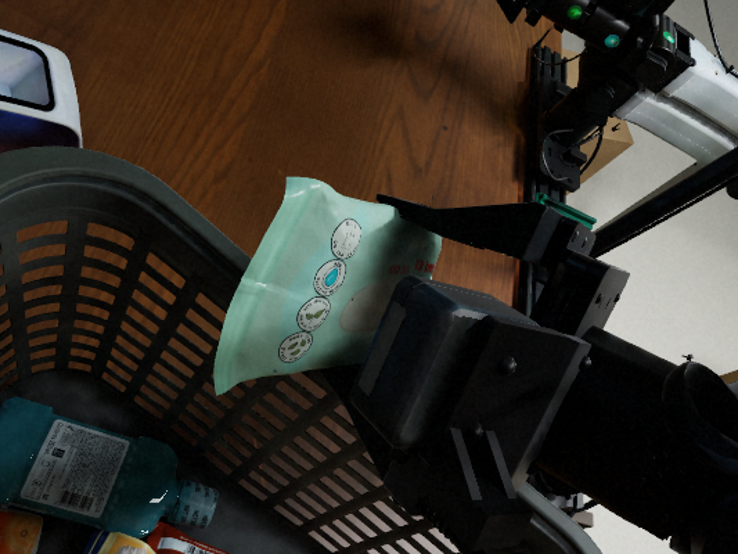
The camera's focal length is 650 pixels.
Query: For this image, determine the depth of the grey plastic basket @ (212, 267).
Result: ~14.2 inches
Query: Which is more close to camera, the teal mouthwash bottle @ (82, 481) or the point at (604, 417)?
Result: The point at (604, 417)
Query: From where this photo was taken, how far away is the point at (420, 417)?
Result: ~6.8 inches
